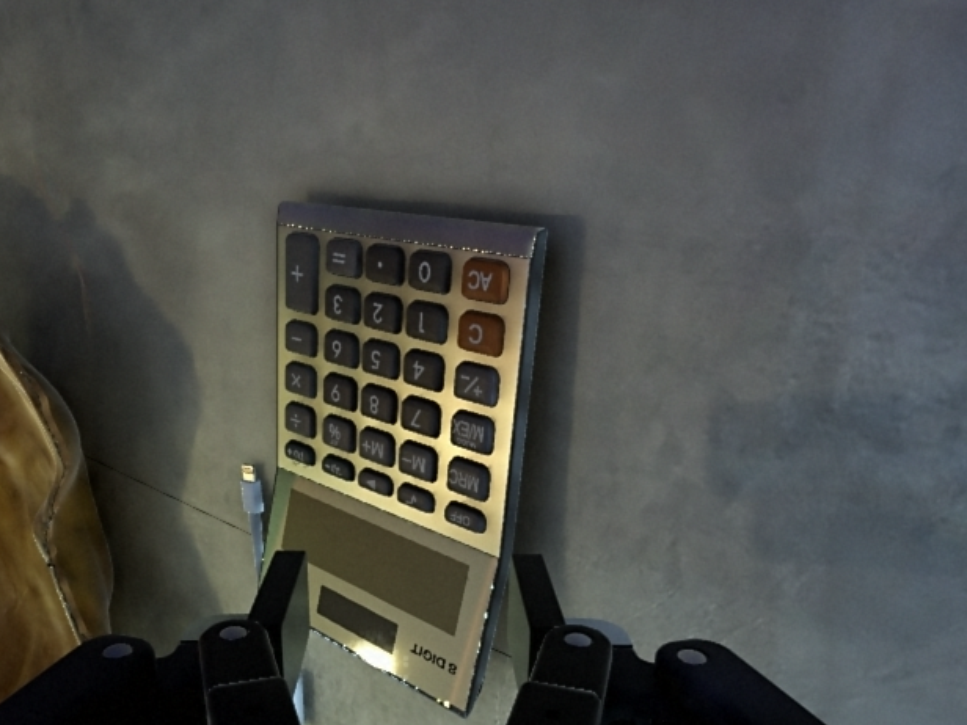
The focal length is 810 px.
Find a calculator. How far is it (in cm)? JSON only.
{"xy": [386, 474], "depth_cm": 25.3}
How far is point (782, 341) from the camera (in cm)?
17.7
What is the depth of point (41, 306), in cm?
41.3
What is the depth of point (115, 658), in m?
0.13
